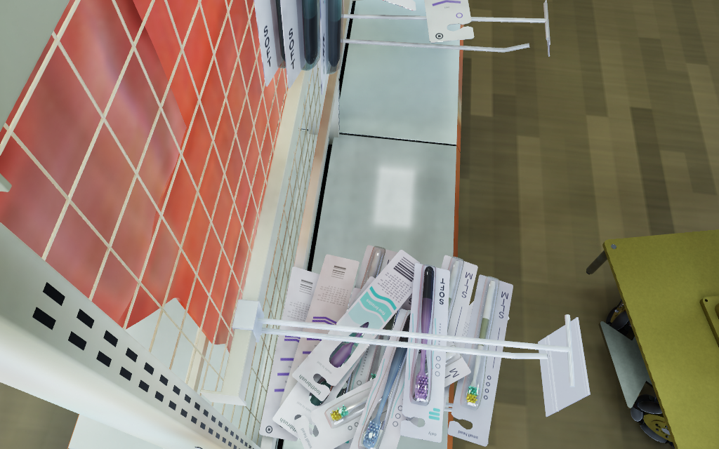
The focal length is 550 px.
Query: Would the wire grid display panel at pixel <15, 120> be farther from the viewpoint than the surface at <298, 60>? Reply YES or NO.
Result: NO
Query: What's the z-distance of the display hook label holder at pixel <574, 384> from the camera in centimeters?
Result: 44.4
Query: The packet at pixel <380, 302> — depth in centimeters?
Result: 74.9
